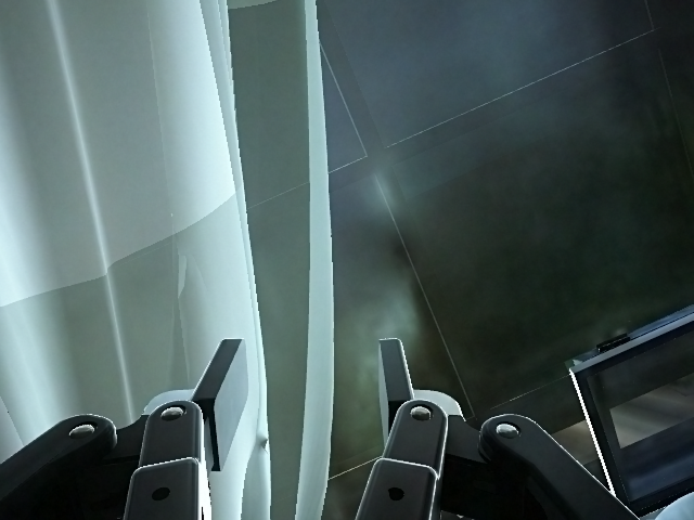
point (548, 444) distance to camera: 0.10 m
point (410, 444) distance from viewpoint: 0.10 m
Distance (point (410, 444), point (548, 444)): 0.03 m
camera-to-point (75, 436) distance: 0.11 m
